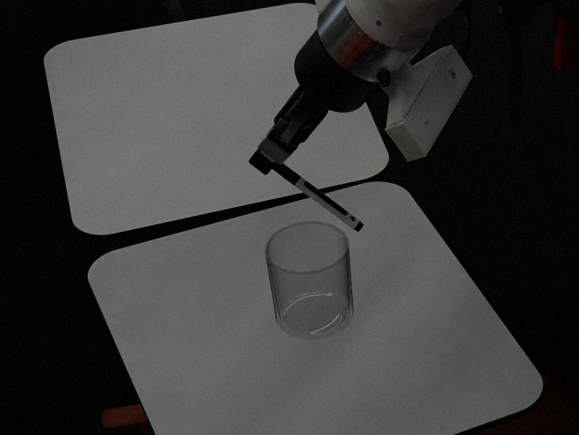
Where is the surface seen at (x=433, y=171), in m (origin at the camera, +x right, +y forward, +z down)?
(0.240, 3.110, -0.076)

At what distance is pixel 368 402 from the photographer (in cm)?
174.9

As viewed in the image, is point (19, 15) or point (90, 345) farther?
point (19, 15)

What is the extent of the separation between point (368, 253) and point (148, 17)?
176.4cm

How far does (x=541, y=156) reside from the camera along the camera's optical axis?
10.223 ft

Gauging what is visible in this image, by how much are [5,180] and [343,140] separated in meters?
1.241

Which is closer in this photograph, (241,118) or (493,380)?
(493,380)

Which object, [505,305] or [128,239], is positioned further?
[128,239]

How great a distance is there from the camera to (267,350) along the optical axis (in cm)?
182.3

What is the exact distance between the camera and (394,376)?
1775mm

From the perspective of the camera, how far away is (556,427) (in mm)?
2597

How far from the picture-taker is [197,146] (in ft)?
6.946

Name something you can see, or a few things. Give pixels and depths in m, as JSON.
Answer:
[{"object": "clear glass", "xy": [310, 277], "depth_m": 1.775}]

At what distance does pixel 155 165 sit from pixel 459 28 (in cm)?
147.6

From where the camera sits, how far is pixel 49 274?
9.806 ft

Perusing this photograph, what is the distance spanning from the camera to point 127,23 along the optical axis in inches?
141.60

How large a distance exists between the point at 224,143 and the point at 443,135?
112.8 cm

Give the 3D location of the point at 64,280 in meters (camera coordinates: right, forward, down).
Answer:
(-0.358, 2.973, 0.100)
